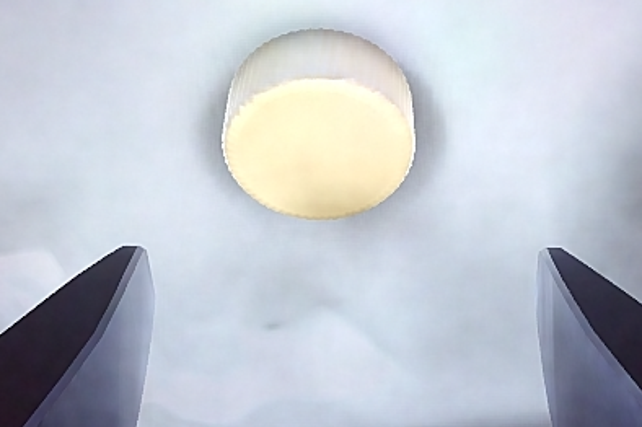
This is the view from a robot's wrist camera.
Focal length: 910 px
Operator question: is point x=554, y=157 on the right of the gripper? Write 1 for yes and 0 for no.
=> 1
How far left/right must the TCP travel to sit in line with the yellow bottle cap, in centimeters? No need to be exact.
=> 1 centimetre left.
